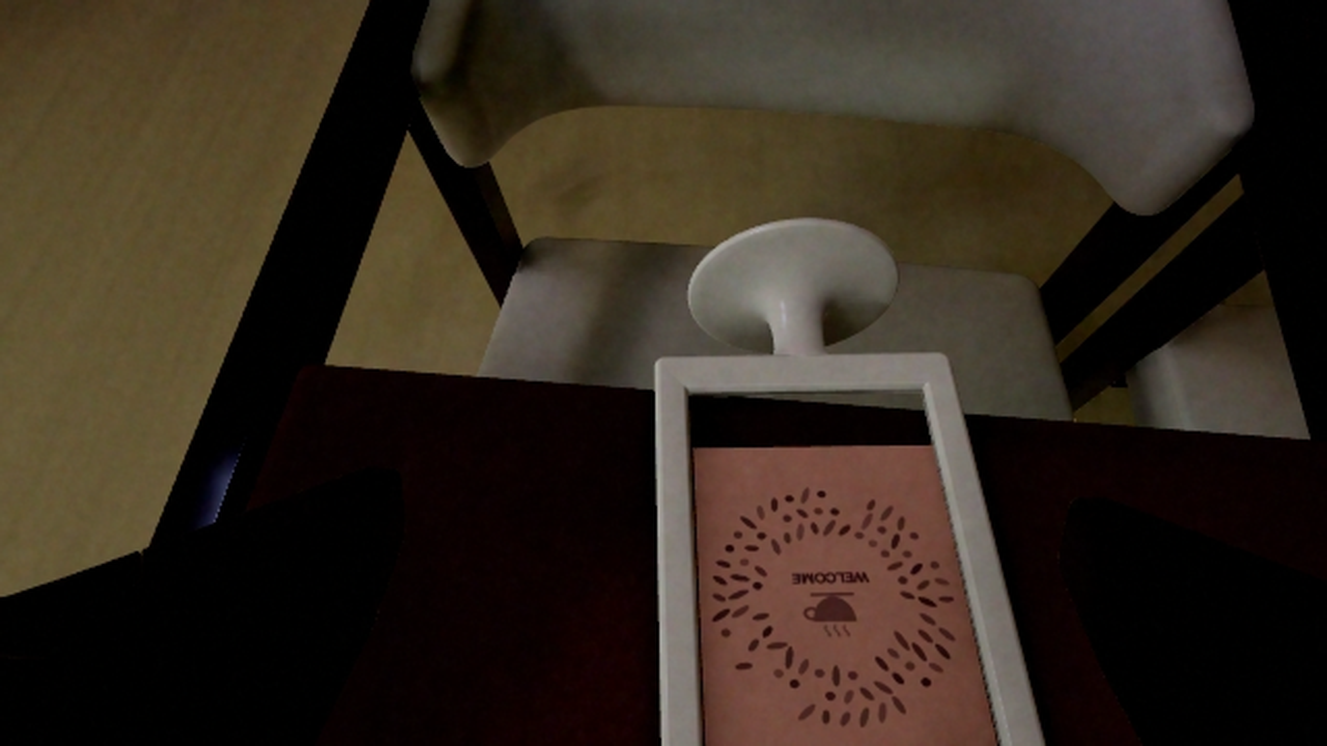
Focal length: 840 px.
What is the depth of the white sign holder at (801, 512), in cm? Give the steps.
Real span ≈ 11.7 cm
Edge pixels: (657, 486), (980, 480)
Span in the image = √((980 − 657)² + (486 − 480)²) = 323 px
Depth = focal length × real span ÷ span in the image = 840 × 11.7 ÷ 323 = 30.4 cm
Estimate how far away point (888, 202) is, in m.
1.439
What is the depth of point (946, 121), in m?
0.712
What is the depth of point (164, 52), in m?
1.688
